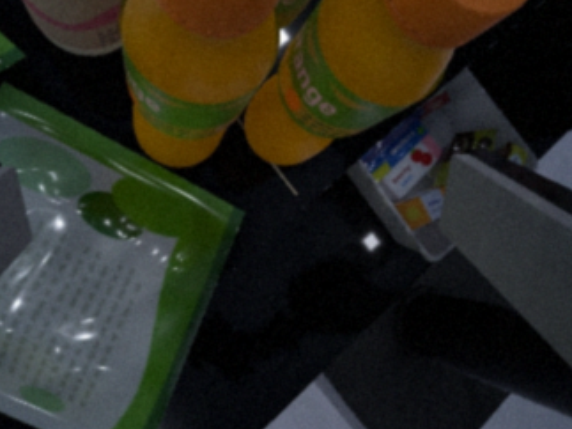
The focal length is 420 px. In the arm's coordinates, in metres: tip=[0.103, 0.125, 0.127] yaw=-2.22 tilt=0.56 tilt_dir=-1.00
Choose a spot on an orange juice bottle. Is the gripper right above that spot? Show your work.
Orange juice bottle: pixel (376, 80)
Going straight down, the gripper lands at: (186, 223)
Gap right in the picture ~ 0.049 m
Gap up in the picture ~ 0.038 m
Picture right, in the arm's axes = (cos(yaw), sin(yaw)) = (cos(-2.22), sin(-2.22)) = (-0.605, -0.797)
Picture up, in the arm's axes = (-sin(yaw), cos(yaw)) = (0.797, -0.605)
Move = gap right * picture right + gap up * picture up = 0.049 * (-0.605, -0.797) + 0.038 * (0.797, -0.605) = (0.001, -0.062) m
New position = tip + move = (0.103, 0.125) + (0.001, -0.062) = (0.104, 0.063) m
Length of the move = sqrt(0.001**2 + (-0.062)**2) = 0.062 m
Lined up (within 0.02 m)? 0.062 >= 0.02, so no
